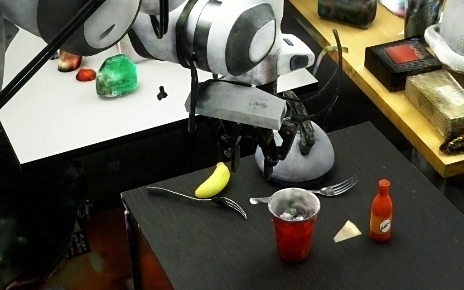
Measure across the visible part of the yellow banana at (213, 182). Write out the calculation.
Real size ≈ 3.1 cm
Edges: (208, 178), (222, 189)
Size in pixels = √((222 - 208)² + (189 - 178)²) = 18 px
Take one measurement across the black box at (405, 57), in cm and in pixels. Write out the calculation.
Real size ≈ 11.8 cm
Edges: (373, 75), (424, 47)
Size in pixels = √((424 - 373)² + (75 - 47)²) = 58 px
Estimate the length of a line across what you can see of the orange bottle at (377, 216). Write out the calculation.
Real size ≈ 3.3 cm
Edges: (370, 216), (391, 218)
Size in pixels = √((391 - 370)² + (218 - 216)²) = 21 px
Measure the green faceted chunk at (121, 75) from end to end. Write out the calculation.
Real size ≈ 9.1 cm
Edges: (95, 75), (137, 75)
Size in pixels = 137 - 95 = 42 px
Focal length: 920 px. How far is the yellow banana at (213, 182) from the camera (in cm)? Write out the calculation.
Depth = focal length · real size / size in pixels = 920 · 3.1 / 18 = 158.4 cm
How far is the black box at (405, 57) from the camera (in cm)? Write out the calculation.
Depth = focal length · real size / size in pixels = 920 · 11.8 / 58 = 187.2 cm
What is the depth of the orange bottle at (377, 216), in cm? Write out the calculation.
Depth = focal length · real size / size in pixels = 920 · 3.3 / 21 = 144.6 cm
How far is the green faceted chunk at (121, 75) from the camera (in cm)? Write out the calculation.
Depth = focal length · real size / size in pixels = 920 · 9.1 / 42 = 199.3 cm
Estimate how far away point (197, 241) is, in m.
1.50
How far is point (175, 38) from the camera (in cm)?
115.4
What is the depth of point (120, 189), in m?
2.82
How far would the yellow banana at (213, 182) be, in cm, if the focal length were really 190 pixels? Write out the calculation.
Depth = focal length · real size / size in pixels = 190 · 3.1 / 18 = 32.7 cm
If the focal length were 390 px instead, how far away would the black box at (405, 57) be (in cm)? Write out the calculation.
Depth = focal length · real size / size in pixels = 390 · 11.8 / 58 = 79.3 cm
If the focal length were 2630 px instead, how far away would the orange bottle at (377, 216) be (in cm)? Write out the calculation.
Depth = focal length · real size / size in pixels = 2630 · 3.3 / 21 = 413.3 cm
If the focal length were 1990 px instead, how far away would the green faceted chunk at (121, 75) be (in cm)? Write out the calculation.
Depth = focal length · real size / size in pixels = 1990 · 9.1 / 42 = 431.2 cm
